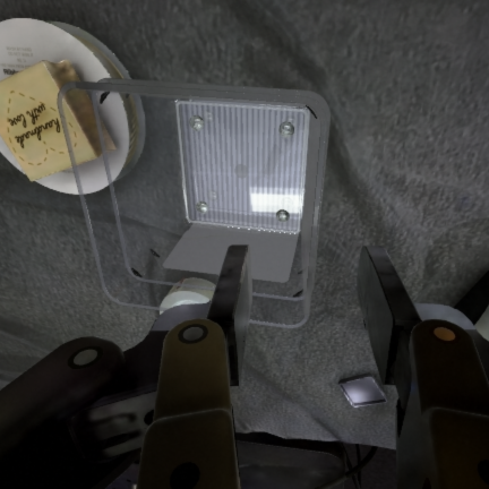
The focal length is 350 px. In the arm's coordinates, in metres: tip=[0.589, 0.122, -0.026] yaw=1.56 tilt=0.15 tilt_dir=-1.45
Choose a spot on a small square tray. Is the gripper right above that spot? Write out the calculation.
Small square tray: pixel (355, 388)
Where the gripper would land: (311, 235)
Error right in the image ≈ 0.037 m
Error up in the image ≈ -0.197 m
Image right, in the arm's axes = (cos(yaw), sin(yaw)) = (cos(1.56), sin(1.56)) = (0.011, 1.000)
Image up, in the arm's axes = (-sin(yaw), cos(yaw)) = (-1.000, 0.011)
Move = error right × image right + error up × image up = 0.037 × (0.011, 1.000) + (-0.197) × (-1.000, 0.011) = (0.197, 0.035) m
New position = tip + move = (0.589, 0.122) + (0.197, 0.035) = (0.786, 0.157) m
Length of the move = √(0.197² + 0.035²) = 0.200 m
Lined up (within 0.02 m)? 0.200 ≥ 0.02, so no
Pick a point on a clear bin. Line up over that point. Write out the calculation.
Clear bin: pixel (230, 176)
Where the gripper would land: (311, 235)
Error right in the image ≈ -0.054 m
Error up in the image ≈ -0.001 m
Image right, in the arm's axes = (cos(yaw), sin(yaw)) = (cos(1.56), sin(1.56)) = (0.011, 1.000)
Image up, in the arm's axes = (-sin(yaw), cos(yaw)) = (-1.000, 0.011)
Move = error right × image right + error up × image up = -0.054 × (0.011, 1.000) + (-0.001) × (-1.000, 0.011) = (0.000, -0.054) m
New position = tip + move = (0.589, 0.122) + (0.000, -0.054) = (0.589, 0.068) m
Length of the move = √(0.000² + (-0.054)²) = 0.054 m
Lined up before moving (within 0.02 m)? 0.054 ≥ 0.02, so no
